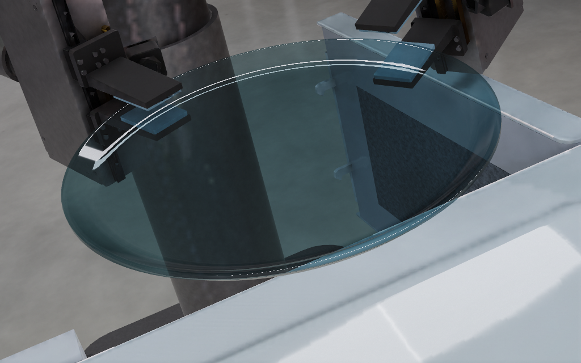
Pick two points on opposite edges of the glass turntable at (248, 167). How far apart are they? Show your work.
True span ≈ 24.2 cm
Edges: (63, 211), (500, 108)
Apparent span = √((500 − 63)² + (211 − 108)²) = 449 px
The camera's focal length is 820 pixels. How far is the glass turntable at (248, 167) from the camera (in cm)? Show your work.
Depth = focal length × true span ÷ apparent span = 820 × 24.2 ÷ 449 = 44.2 cm
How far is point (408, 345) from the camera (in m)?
0.412
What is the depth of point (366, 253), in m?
0.485
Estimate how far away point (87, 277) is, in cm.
239.0
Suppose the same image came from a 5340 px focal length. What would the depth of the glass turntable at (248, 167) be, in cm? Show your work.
Depth = focal length × true span ÷ apparent span = 5340 × 24.2 ÷ 449 = 287.8 cm
